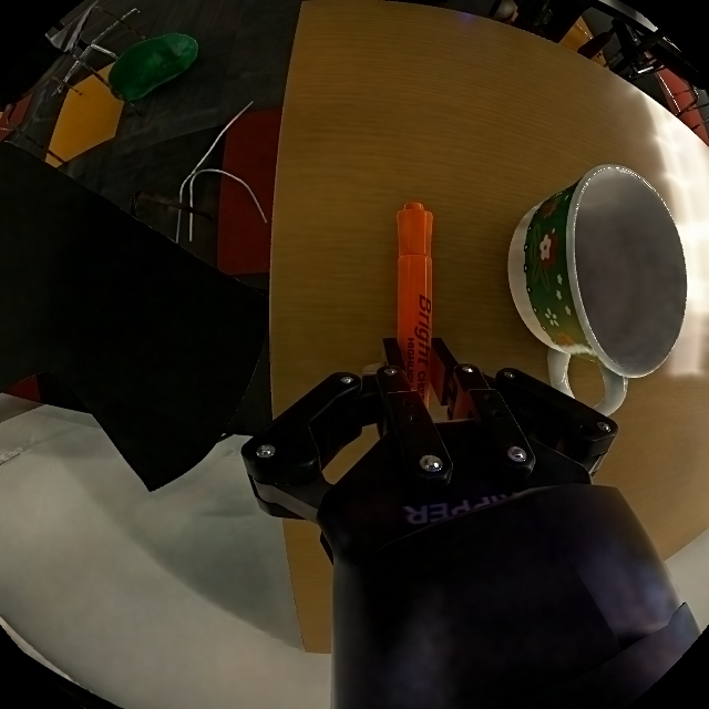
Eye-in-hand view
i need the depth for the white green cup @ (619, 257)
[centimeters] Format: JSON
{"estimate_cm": 16.2}
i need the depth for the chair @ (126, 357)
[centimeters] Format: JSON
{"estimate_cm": 51.8}
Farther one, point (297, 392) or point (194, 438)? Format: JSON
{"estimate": "point (194, 438)"}
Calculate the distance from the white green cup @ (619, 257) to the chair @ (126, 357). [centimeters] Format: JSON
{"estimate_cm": 76.7}
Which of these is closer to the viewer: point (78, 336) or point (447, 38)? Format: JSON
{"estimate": "point (447, 38)"}
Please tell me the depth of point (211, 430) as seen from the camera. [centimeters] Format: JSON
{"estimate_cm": 51.2}
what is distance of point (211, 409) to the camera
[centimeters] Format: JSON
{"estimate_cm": 50.7}
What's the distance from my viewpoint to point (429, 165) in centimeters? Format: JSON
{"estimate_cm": 18.6}
